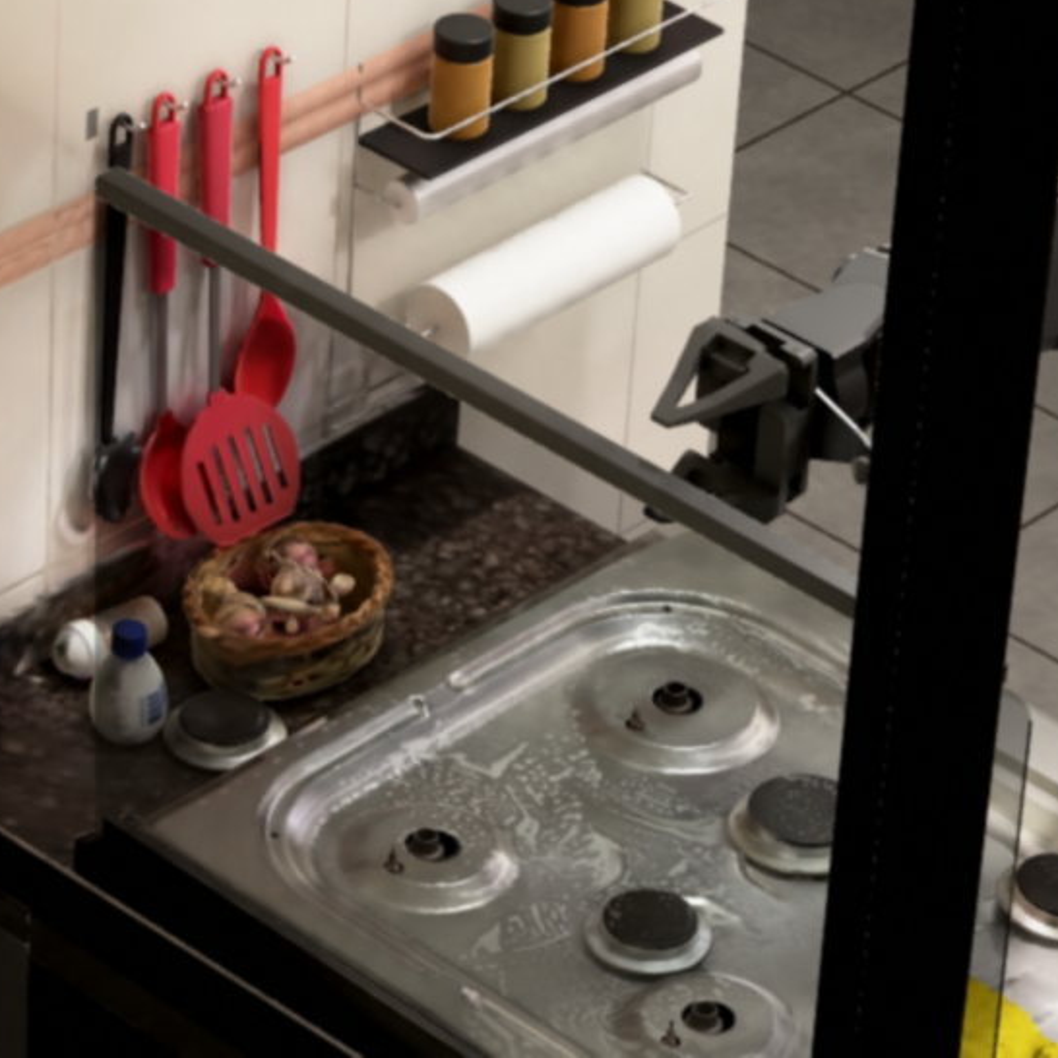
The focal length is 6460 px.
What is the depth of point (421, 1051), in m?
4.079
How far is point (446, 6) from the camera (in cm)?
452.2
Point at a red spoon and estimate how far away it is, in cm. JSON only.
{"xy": [274, 124], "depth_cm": 441.1}
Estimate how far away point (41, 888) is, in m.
4.236
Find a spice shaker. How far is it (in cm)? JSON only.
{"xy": [466, 59], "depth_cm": 447.5}
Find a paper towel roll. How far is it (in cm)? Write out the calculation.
Position in the image: (615, 248)
Edge pixels: (523, 231), (564, 309)
Span in pixels = √((564 - 523)² + (309 - 231)²) = 88 px
Actual span ≈ 6.4 cm
Depth = focal length × actual span / span in pixels = 6460 × 6.4 / 88 = 469.8 cm
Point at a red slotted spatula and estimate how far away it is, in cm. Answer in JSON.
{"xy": [214, 136], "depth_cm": 436.7}
